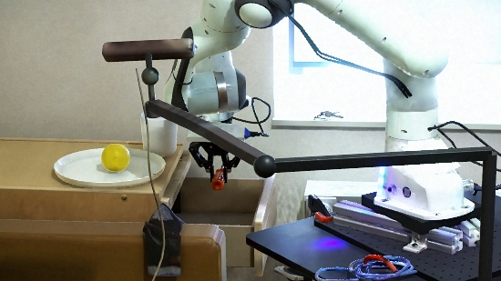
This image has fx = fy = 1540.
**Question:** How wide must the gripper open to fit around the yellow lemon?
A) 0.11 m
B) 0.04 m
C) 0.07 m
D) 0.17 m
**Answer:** C) 0.07 m

